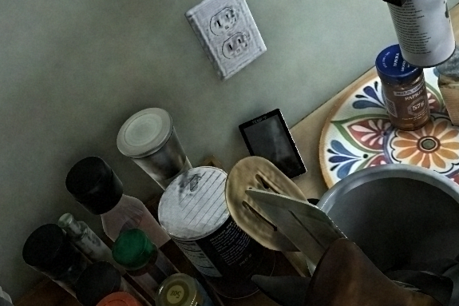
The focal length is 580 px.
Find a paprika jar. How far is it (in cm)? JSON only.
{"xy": [407, 89], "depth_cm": 66.8}
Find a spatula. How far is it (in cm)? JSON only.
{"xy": [310, 229], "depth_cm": 39.8}
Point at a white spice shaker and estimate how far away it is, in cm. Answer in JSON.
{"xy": [426, 19], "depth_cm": 50.8}
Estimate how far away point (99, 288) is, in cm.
60.6
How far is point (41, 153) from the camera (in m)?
0.638
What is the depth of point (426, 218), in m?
0.539
